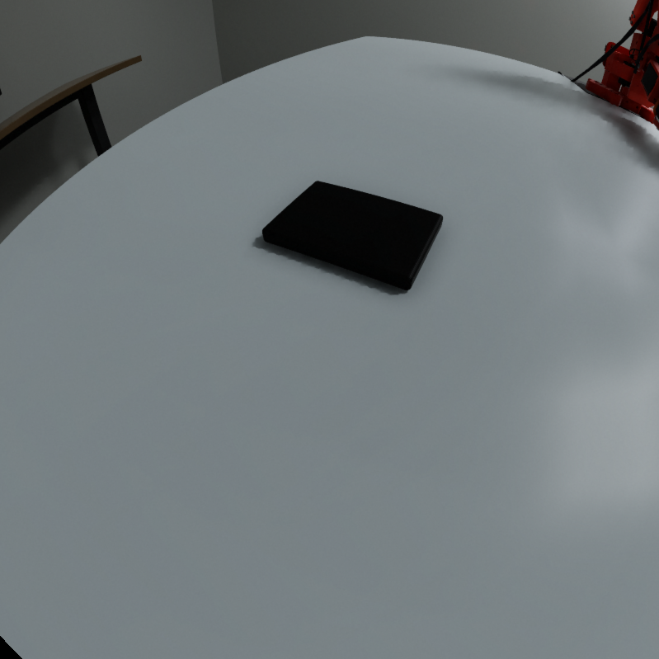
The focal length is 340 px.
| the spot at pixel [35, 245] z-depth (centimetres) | 9 |
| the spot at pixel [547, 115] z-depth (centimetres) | 15 |
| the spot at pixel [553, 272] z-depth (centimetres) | 7 |
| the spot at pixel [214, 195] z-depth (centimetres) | 9 |
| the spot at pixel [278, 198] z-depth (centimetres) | 9 |
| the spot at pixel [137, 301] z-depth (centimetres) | 7 |
